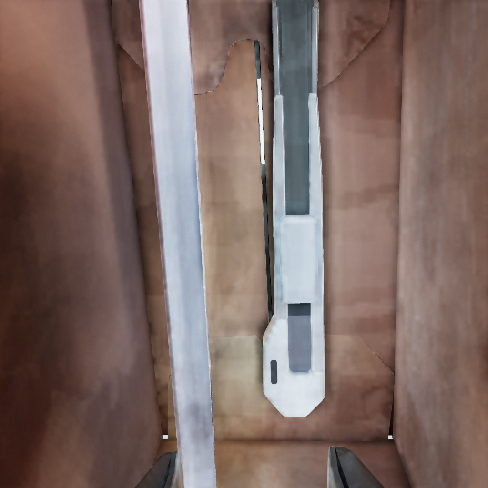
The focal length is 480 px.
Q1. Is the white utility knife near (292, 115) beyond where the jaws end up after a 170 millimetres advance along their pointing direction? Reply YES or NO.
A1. NO

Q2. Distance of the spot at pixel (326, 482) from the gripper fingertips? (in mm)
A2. roughly 114 millimetres

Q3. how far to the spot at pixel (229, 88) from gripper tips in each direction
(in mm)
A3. About 6 millimetres to the left, 67 millimetres up and 117 millimetres forward.

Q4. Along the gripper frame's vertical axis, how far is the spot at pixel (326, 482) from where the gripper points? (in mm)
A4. The up/down offset of the spot at pixel (326, 482) from the tool axis, in the gripper's own frame, is 79 millimetres down.

